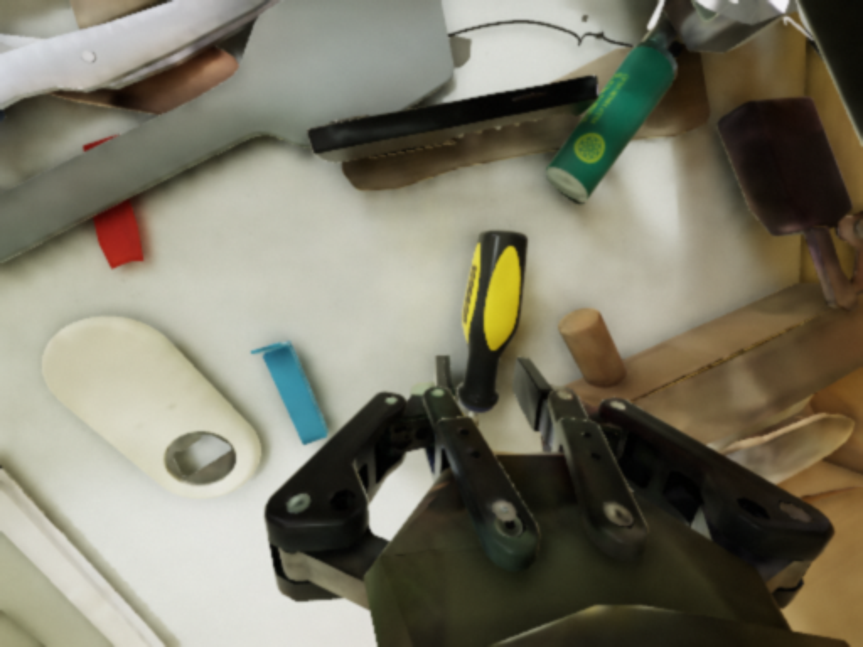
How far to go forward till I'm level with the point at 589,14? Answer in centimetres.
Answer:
3.4 centimetres.
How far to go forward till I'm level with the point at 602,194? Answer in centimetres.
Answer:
3.2 centimetres.
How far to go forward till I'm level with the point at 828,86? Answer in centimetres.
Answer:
5.3 centimetres.
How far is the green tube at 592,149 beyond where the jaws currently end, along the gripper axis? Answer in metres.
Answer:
0.007 metres.
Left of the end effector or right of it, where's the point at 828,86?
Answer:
Right.
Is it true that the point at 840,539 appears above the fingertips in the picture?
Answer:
No.
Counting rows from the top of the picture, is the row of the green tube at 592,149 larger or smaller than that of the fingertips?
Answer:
Smaller.
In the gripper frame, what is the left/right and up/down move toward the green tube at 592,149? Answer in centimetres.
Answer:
4.9 centimetres to the right / 11.2 centimetres up.
